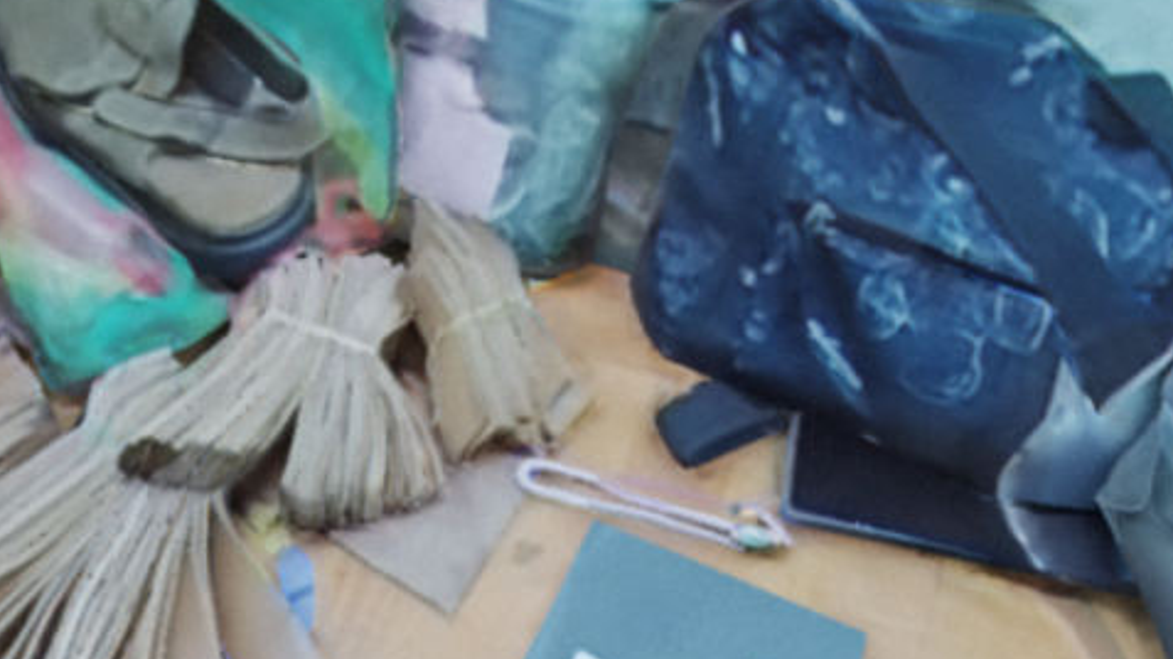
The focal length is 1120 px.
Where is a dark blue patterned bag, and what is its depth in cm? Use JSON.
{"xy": [861, 163], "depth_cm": 56.0}
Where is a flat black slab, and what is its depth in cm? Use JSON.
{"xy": [901, 500], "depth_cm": 55.2}
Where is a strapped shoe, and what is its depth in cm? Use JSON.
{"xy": [200, 227], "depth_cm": 62.6}
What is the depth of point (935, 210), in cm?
55.5
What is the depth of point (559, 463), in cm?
57.5
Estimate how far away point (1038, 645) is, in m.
0.515
